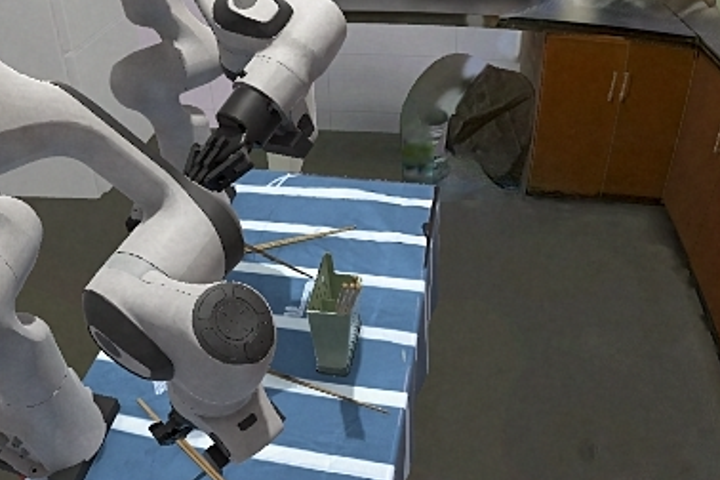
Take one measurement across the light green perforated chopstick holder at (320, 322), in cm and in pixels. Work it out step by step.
Real size ≈ 15.9 cm
Edges: (319, 365), (342, 274)
Apparent size = √((342 − 319)² + (365 − 274)²) = 94 px
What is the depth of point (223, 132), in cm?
79.8
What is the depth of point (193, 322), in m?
0.486
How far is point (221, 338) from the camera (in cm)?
48.7
